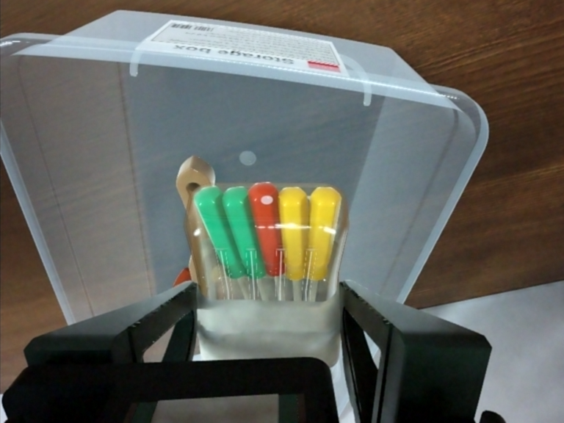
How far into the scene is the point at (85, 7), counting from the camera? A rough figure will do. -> ~20 centimeters
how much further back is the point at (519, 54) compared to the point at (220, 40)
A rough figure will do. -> ~6 centimeters
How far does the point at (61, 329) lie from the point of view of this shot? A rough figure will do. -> ~10 centimeters
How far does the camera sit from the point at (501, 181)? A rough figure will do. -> ~28 centimeters
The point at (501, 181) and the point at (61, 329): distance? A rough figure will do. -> ~29 centimeters
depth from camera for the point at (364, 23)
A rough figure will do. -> ~21 centimeters
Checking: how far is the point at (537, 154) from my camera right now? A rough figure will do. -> ~26 centimeters
